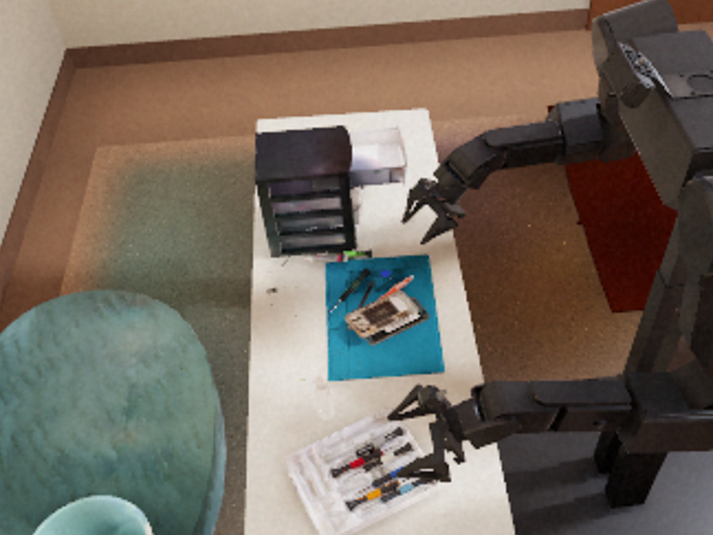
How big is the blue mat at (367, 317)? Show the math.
Actual span ≈ 23.4 cm
Edge pixels: (325, 321), (437, 313)
Span in pixels = sqrt((437 - 325)^2 + (321 - 313)^2) = 112 px
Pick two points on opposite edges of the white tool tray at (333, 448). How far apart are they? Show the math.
Actual span ≈ 23.5 cm
Edge pixels: (301, 503), (417, 445)
Span in pixels = sqrt((417 - 301)^2 + (503 - 445)^2) = 130 px
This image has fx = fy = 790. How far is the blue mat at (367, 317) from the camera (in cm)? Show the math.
Distance from the camera = focal length * actual span / span in pixels = 790 * 23.4 / 112 = 165.1 cm
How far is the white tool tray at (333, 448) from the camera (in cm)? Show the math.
Distance from the camera = focal length * actual span / span in pixels = 790 * 23.5 / 130 = 142.8 cm
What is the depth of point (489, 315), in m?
2.58
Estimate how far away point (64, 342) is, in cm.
235.7
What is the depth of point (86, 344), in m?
2.35
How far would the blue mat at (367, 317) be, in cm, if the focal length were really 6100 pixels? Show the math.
Distance from the camera = focal length * actual span / span in pixels = 6100 * 23.4 / 112 = 1274.5 cm
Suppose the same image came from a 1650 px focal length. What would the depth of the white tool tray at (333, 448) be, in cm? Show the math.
Distance from the camera = focal length * actual span / span in pixels = 1650 * 23.5 / 130 = 298.3 cm
